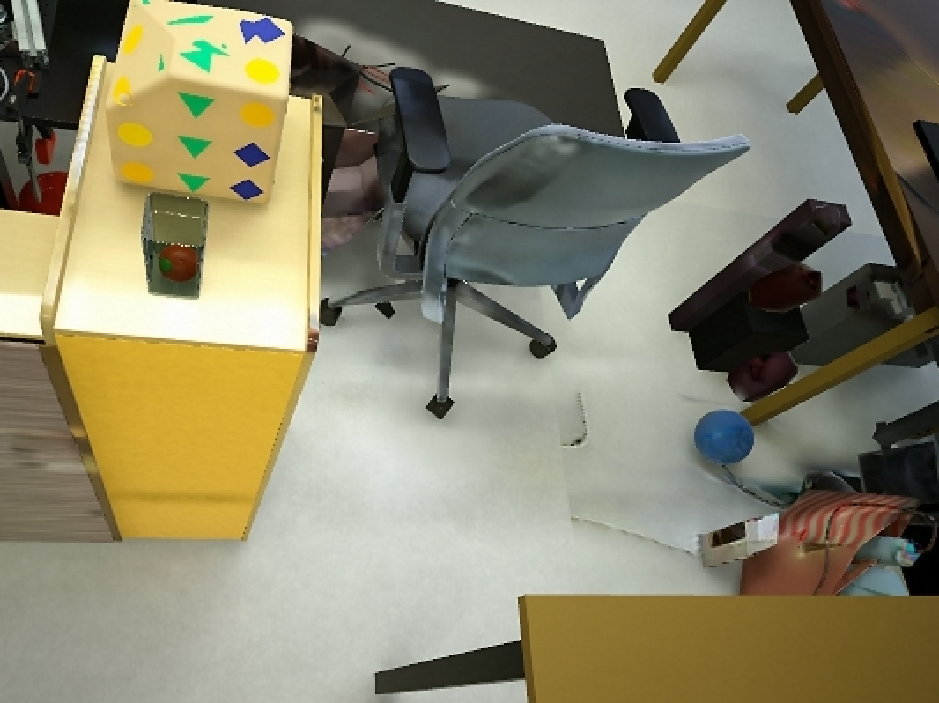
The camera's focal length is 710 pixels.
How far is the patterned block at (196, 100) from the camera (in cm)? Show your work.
True span: about 20.0 cm
Opposite edges: (183, 191), (211, 7)
Span in pixels = sqrt((211 - 183)^2 + (191 - 7)^2) = 186 px
Distance = focal length * true span / span in pixels = 710 * 20.0 / 186 = 76.3 cm
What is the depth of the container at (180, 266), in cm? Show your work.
True span: about 5.8 cm
Opposite edges: (141, 242), (204, 249)
Span in pixels = sqrt((204 - 141)^2 + (249 - 242)^2) = 63 px
Distance = focal length * true span / span in pixels = 710 * 5.8 / 63 = 65.4 cm
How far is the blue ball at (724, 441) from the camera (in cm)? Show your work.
True span: about 16.1 cm
Opposite edges: (724, 408), (724, 464)
Span in pixels = 464 - 408 = 56 px
Distance = focal length * true span / span in pixels = 710 * 16.1 / 56 = 204.1 cm
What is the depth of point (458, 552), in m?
1.79
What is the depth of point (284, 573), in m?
1.65
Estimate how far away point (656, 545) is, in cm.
196.1
